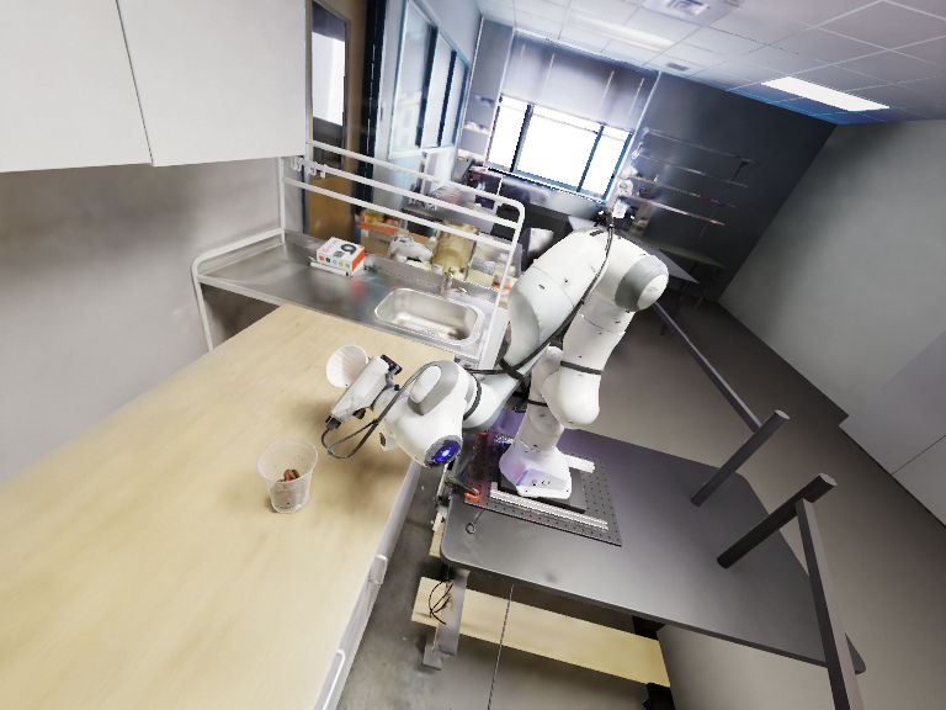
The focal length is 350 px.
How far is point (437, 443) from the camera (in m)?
0.56
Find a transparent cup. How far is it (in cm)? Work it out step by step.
Position in the image: (299, 450)
Edges: (287, 438), (287, 512)
Size in the image = 512 - 438 = 74 px
True size ≈ 14.0 cm
Distance from the camera = focal length · true size / size in the image = 350 · 14.0 / 74 = 66.2 cm
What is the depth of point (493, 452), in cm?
113.6
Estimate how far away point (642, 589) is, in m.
0.89
